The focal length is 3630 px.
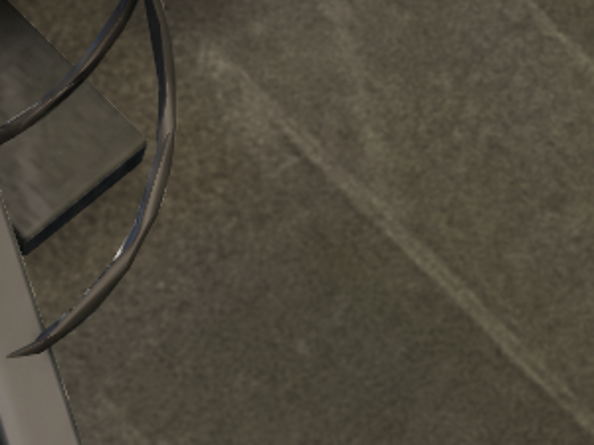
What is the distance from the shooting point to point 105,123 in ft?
5.586

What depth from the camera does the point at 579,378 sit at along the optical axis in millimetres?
1708

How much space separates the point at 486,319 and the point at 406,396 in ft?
0.188

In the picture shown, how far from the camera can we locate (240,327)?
1690 millimetres

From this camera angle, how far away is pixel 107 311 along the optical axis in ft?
5.519

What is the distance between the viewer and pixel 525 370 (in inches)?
67.13

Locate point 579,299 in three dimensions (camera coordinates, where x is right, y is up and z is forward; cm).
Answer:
(13.4, -3.7, 172.6)

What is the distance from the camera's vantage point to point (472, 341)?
1707 mm

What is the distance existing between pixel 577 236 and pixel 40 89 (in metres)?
0.266

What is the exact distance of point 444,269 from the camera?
172.1 cm

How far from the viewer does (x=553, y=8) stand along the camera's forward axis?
179.6 cm

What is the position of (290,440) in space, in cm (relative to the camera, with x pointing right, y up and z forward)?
(-0.3, -10.0, 166.9)

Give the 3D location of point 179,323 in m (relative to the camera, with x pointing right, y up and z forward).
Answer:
(-0.055, -0.047, 1.686)

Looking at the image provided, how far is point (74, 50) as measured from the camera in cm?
174.1
